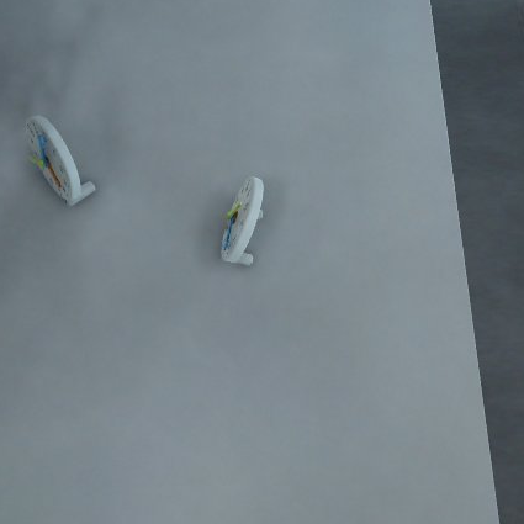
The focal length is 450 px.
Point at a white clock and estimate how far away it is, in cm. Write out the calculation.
Location: (247, 215)
Edge pixels: (234, 262), (253, 176)
Size in pixels = √((253 − 234)² + (262 − 176)²) = 88 px
Real size ≈ 9.0 cm
Depth = focal length × real size ÷ size in pixels = 450 × 9.0 ÷ 88 = 46.0 cm
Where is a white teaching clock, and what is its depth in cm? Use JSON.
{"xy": [42, 132], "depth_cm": 45.6}
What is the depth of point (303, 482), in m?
0.43
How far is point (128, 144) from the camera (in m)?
0.55
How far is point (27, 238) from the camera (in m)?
0.51
